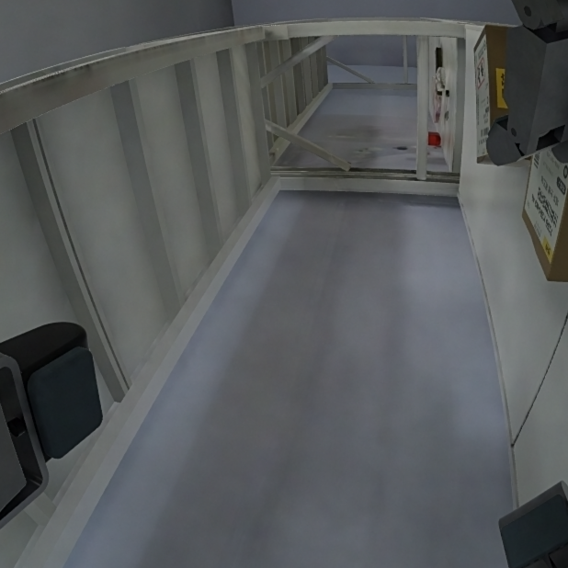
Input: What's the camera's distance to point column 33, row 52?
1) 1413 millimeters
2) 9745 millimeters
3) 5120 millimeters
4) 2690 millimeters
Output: 1)
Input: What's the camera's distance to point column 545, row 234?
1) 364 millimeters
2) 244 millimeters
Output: 2)
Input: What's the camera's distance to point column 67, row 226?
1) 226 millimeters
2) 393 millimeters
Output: 2)
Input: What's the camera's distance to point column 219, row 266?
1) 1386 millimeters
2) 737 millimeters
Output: 2)
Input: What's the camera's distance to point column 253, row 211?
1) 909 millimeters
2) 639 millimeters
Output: 1)
